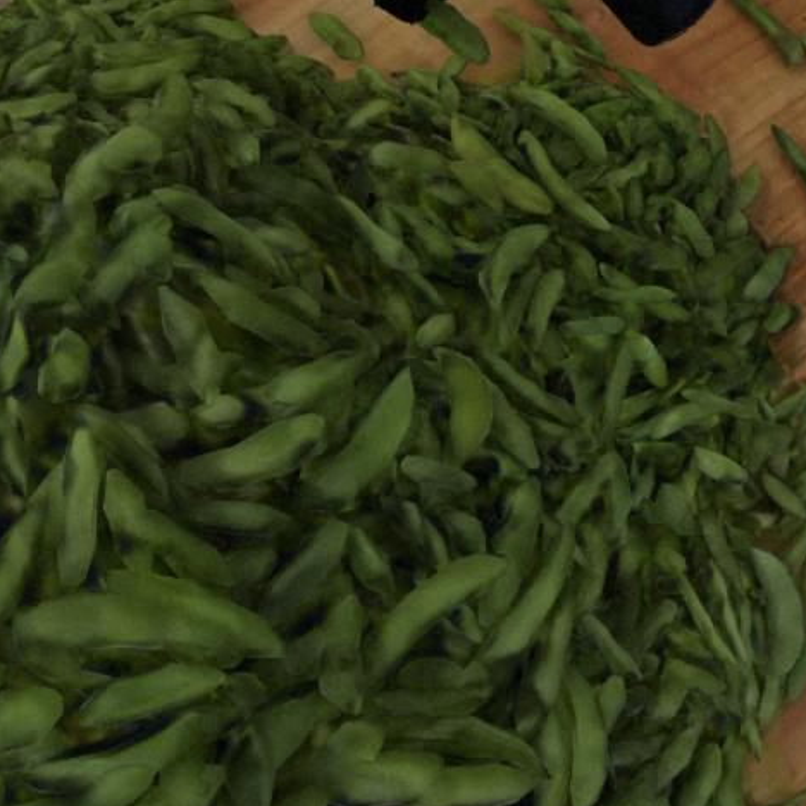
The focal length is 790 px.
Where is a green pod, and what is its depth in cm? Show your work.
Position in the image: (469, 388)
Edge pixels: (462, 356), (475, 447)
Apparent span = √((475 - 462)² + (447 - 356)²) = 92 px
Physical span ≈ 3.0 cm
Distance from the camera = focal length × physical span / apparent span = 790 × 3.0 / 92 = 25.8 cm
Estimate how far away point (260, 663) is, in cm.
20.0
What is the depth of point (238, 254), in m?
0.24
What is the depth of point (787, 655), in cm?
26.9
